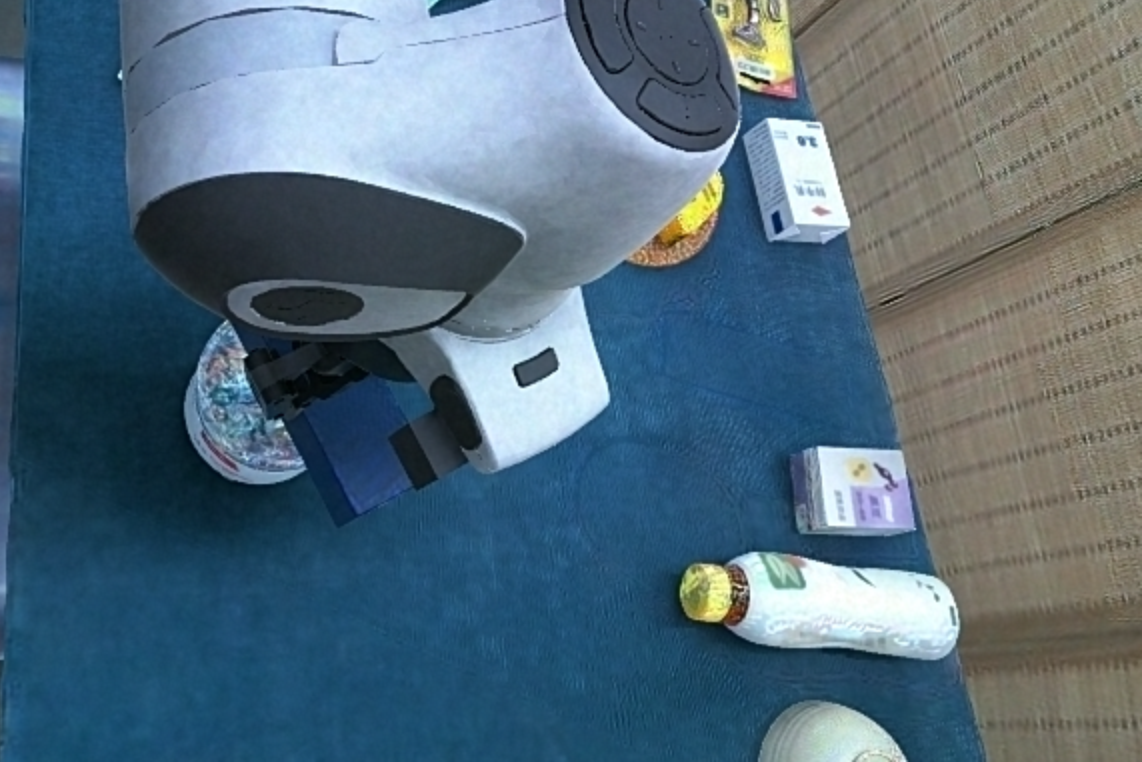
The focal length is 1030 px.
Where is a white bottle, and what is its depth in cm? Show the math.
Pixel: (797, 603)
Opposite edges: (832, 645), (844, 566)
Apparent span = sqrt((844 - 832)^2 + (645 - 566)^2) = 80 px
Actual span ≈ 5.8 cm
Distance = focal length * actual span / apparent span = 1030 * 5.8 / 80 = 74.7 cm
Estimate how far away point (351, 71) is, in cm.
27.1
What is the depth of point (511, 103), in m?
0.273
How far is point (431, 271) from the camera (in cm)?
28.8
